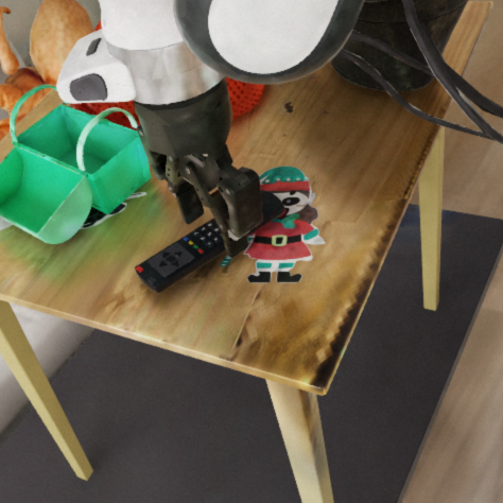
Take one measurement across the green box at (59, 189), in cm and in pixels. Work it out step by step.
Physical span ≈ 13.4 cm
Edge pixels: (37, 237), (95, 114)
Span in pixels = √((95 - 37)² + (237 - 114)²) = 136 px
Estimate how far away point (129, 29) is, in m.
0.500
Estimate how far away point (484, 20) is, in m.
0.868
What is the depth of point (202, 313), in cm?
64.1
